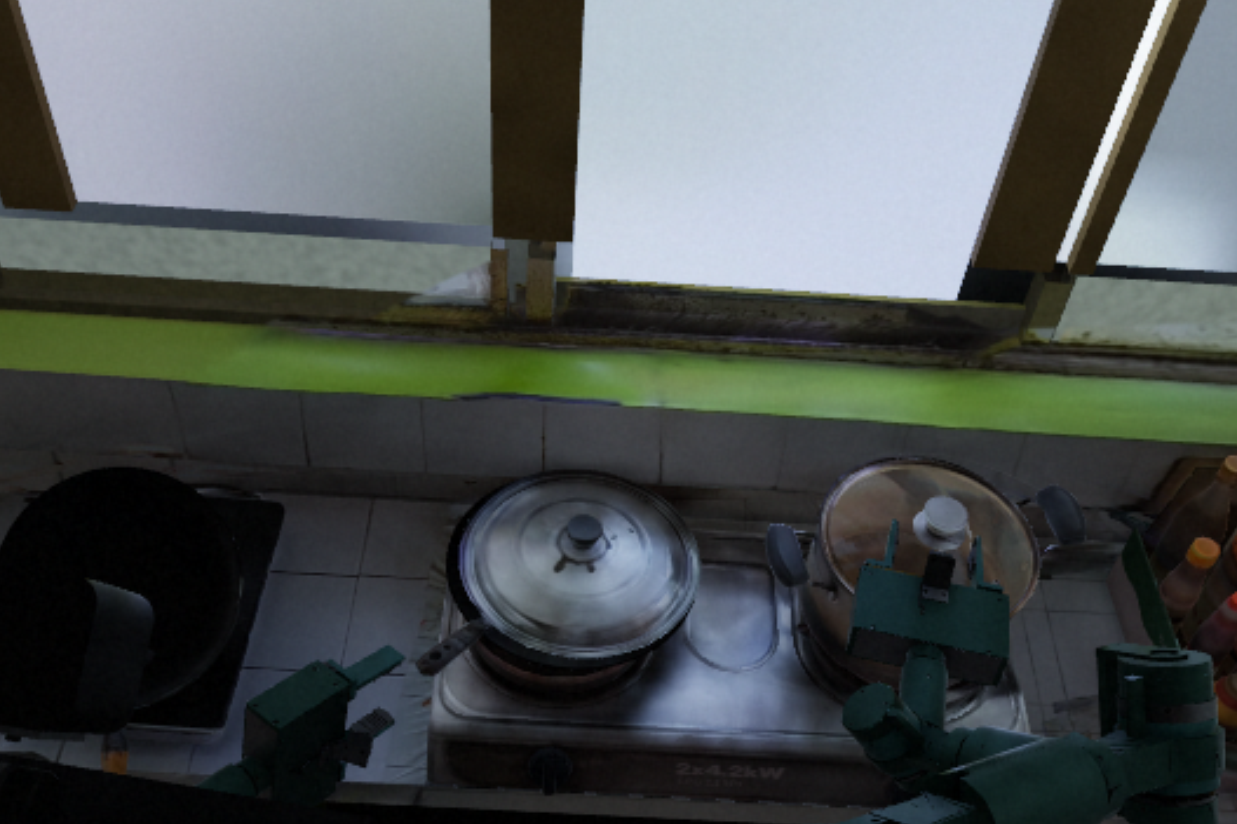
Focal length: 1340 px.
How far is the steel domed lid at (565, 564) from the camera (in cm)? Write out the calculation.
Actual size ≈ 28.7 cm
Endpoints: (460, 564), (698, 564)
Size in the image = 698 - 460 = 238 px
Distance = focal length × actual size / size in the image = 1340 × 28.7 / 238 = 161.6 cm
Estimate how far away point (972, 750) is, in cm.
109.2
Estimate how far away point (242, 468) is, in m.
1.834
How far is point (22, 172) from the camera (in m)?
1.550
